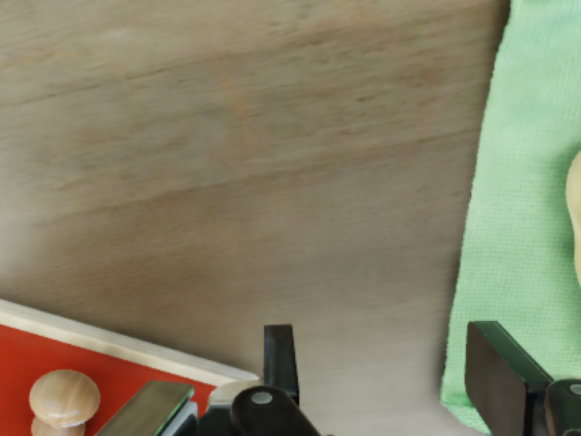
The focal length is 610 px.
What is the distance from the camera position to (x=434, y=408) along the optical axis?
27.7 cm

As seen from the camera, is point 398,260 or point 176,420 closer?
point 176,420

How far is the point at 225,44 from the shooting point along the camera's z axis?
0.210 metres

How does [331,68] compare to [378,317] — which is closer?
[331,68]

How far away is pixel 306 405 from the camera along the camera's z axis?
277mm

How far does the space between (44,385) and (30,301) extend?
64 millimetres

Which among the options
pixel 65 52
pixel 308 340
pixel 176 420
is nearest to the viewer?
pixel 176 420

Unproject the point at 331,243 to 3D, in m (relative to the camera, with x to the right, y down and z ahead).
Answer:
(0.016, 0.010, 0.242)

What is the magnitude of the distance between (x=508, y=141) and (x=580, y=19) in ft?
0.146

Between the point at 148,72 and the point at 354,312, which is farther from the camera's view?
the point at 354,312

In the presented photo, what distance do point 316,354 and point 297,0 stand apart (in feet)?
0.475

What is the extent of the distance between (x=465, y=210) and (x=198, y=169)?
103 millimetres

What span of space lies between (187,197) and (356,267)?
0.073 m

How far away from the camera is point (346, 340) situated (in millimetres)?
261

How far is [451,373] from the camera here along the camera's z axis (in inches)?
10.23

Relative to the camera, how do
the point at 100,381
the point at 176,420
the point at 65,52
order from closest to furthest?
the point at 176,420 < the point at 65,52 < the point at 100,381

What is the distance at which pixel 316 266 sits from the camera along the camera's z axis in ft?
0.808

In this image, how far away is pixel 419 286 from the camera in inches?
9.85

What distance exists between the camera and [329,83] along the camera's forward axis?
0.216 metres

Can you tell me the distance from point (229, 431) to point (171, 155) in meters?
0.133

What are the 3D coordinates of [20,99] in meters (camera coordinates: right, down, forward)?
(-0.097, -0.043, 0.218)

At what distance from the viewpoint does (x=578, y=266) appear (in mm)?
232

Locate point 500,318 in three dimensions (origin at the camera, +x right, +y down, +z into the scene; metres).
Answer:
(0.087, 0.042, 0.254)
